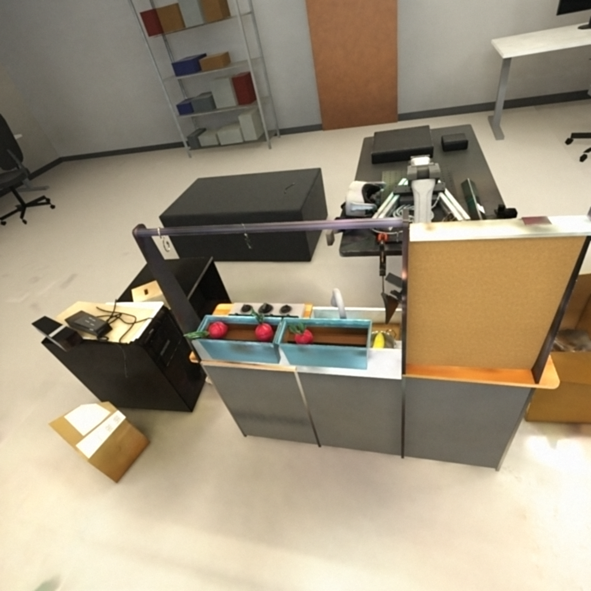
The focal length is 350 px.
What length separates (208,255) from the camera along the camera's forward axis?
2696 millimetres

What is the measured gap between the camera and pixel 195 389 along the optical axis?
176.7 centimetres

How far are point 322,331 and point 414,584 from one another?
0.866 m

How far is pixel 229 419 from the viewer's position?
1.674m

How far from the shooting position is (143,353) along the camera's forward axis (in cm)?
144.3

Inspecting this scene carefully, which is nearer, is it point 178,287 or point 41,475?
point 178,287

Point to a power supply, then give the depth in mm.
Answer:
(92, 325), 1456 mm

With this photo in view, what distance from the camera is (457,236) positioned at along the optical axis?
69.4 centimetres

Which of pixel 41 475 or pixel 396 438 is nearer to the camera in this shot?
pixel 396 438

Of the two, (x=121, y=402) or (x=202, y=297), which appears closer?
(x=121, y=402)

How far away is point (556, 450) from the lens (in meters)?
1.312

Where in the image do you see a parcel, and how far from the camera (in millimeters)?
(115, 442), 1491 millimeters

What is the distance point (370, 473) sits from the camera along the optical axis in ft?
4.518

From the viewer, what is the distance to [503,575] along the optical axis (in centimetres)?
108.6

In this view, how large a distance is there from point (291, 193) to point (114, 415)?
169.4 cm

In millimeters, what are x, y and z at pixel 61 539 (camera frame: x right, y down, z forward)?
(-944, 987, 1411)

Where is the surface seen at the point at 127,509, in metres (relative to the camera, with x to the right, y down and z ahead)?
(-0.699, 0.888, 1.451)

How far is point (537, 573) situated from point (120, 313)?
5.792 feet

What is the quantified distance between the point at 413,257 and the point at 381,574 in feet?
3.471
